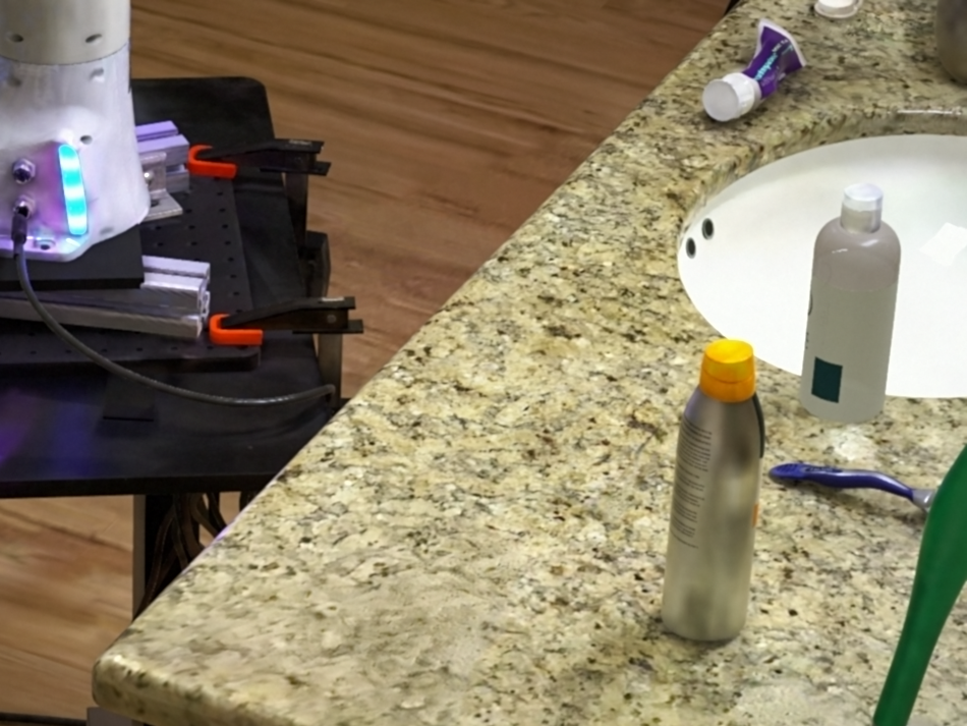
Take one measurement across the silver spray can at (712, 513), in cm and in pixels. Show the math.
Real size ~ 5.2 cm
Opposite edges: (670, 509), (757, 518)
Size in pixels = sqrt((757 - 670)**2 + (518 - 509)**2) = 87 px
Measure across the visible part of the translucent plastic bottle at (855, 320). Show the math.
Real size ~ 5.6 cm
Opposite edges: (807, 316), (893, 324)
Size in pixels = sqrt((893 - 807)**2 + (324 - 316)**2) = 86 px
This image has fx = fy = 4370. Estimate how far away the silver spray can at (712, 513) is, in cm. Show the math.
Depth = focal length * real size / size in pixels = 4370 * 5.2 / 87 = 261.2 cm
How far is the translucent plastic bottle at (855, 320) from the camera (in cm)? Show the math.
Depth = focal length * real size / size in pixels = 4370 * 5.6 / 86 = 284.6 cm
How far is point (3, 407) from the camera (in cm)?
309.3
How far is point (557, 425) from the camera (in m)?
2.874
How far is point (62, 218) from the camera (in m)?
3.156
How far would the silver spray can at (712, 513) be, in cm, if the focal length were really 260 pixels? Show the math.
Depth = focal length * real size / size in pixels = 260 * 5.2 / 87 = 15.5 cm
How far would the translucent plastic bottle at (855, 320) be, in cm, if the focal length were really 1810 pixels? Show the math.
Depth = focal length * real size / size in pixels = 1810 * 5.6 / 86 = 117.9 cm
